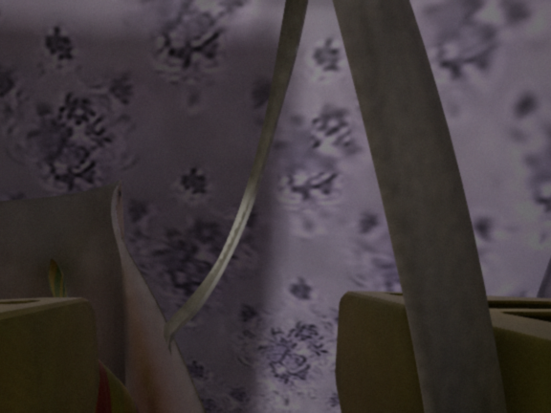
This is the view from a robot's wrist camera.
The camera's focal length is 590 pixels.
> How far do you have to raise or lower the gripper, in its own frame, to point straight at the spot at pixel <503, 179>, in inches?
1.1 in down.
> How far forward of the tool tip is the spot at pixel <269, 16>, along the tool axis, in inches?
7.5 in.
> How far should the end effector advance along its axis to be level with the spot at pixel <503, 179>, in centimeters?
20.5 cm.
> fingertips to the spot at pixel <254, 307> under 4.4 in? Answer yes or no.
No.
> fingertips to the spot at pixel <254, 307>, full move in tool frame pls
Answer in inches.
0.5 in to the right, 4.2 in down, 9.1 in forward.
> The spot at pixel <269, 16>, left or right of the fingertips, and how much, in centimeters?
1.6 cm to the right.
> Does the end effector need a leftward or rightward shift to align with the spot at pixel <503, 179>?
Right.
